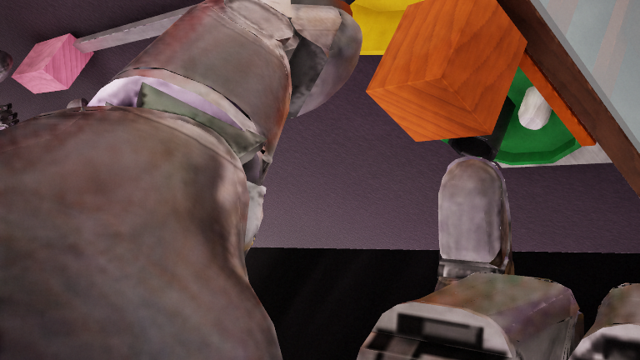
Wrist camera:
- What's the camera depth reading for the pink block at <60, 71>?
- 15.4 inches
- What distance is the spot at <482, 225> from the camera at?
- 5.5 inches
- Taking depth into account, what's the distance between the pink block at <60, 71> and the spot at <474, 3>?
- 12.7 inches
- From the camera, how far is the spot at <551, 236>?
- 14.4 inches
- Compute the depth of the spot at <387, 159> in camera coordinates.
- 14.6 inches
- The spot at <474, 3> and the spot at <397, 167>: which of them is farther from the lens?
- The spot at <397, 167>
